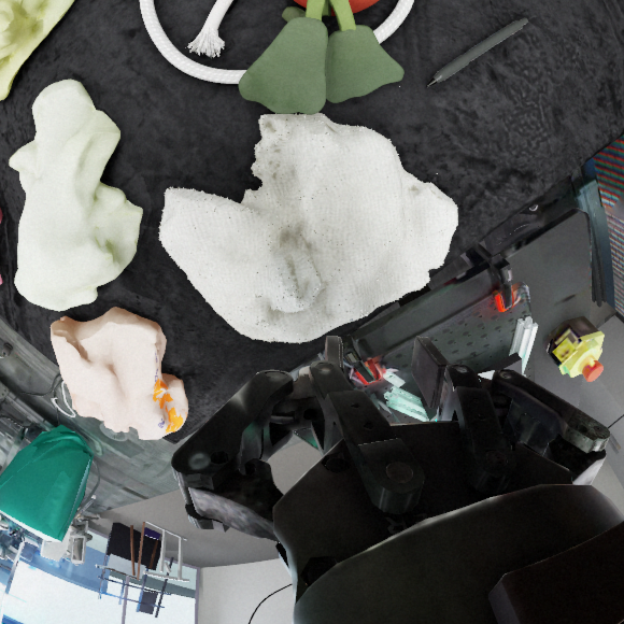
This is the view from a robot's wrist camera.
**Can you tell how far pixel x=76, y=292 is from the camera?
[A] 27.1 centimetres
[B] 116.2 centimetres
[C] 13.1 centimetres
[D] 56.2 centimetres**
[A]

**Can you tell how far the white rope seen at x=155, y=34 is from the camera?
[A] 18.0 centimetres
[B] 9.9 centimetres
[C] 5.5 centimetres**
[A]

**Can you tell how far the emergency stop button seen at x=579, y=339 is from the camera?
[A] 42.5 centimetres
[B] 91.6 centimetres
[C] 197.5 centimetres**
[A]

